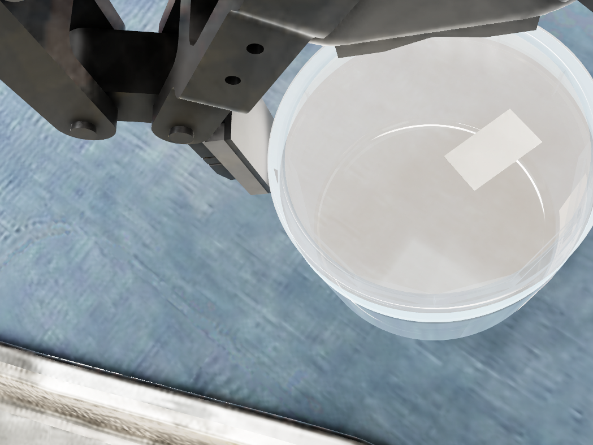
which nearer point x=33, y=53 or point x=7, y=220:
point x=33, y=53
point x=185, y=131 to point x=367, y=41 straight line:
0.042 meters
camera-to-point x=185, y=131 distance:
0.111 meters
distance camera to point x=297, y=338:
0.200 meters
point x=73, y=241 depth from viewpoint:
0.235 meters
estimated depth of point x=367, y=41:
0.088 meters
